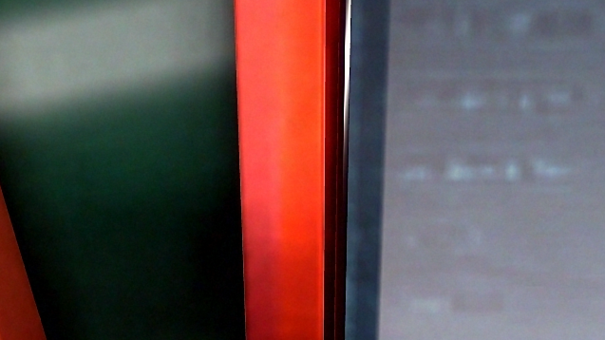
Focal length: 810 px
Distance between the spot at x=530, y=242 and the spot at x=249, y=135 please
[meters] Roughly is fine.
Somewhere around 0.07 m.
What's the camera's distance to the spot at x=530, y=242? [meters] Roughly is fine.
Looks like 0.20 m.
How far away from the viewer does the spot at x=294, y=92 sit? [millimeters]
It's about 177 mm away.
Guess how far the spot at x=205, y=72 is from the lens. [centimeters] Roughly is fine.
20 cm.
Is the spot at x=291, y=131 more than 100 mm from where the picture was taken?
Yes.
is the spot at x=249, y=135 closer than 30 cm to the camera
Yes.
